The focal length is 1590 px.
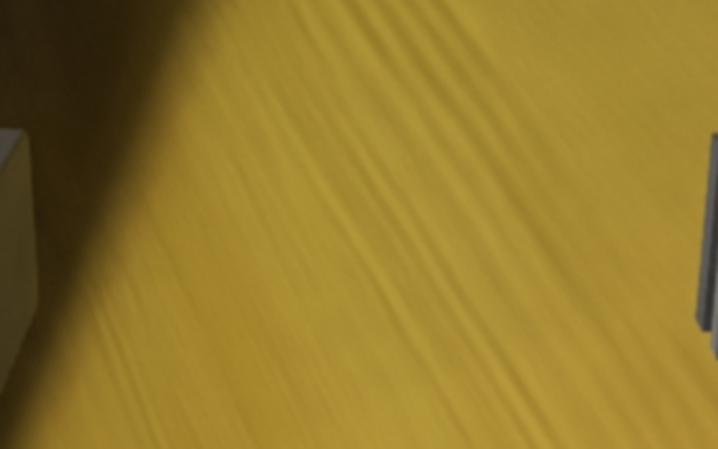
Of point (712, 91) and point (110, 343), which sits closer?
point (712, 91)

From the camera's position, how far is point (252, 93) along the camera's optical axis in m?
0.355

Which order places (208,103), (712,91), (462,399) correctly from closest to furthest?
(712,91) → (462,399) → (208,103)

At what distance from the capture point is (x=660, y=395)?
248mm

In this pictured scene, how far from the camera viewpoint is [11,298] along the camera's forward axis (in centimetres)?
8.9

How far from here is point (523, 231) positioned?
275mm

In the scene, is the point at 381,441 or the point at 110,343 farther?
the point at 110,343

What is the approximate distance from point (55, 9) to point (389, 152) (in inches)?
6.80

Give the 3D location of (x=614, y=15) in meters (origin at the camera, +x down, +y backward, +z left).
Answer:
(-0.034, -0.256, -0.041)

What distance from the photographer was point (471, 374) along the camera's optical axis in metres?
0.288

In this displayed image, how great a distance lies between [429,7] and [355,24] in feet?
0.083

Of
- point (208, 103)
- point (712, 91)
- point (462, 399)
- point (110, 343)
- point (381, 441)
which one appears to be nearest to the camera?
point (712, 91)

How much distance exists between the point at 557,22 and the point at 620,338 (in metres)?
0.055

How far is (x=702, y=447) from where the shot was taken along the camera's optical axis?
0.240 metres

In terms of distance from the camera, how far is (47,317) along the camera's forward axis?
45.5 cm

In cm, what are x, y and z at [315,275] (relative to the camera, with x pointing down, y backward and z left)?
(1.1, -33.3, 0.9)

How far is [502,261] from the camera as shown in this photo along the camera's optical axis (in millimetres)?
280

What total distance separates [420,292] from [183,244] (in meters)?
0.099

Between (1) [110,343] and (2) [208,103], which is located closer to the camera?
(2) [208,103]

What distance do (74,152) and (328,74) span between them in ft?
0.432

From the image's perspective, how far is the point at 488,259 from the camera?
28.4 centimetres

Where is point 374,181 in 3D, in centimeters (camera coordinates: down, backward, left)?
(-0.9, -31.4, -0.3)

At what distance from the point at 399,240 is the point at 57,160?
17.0 cm
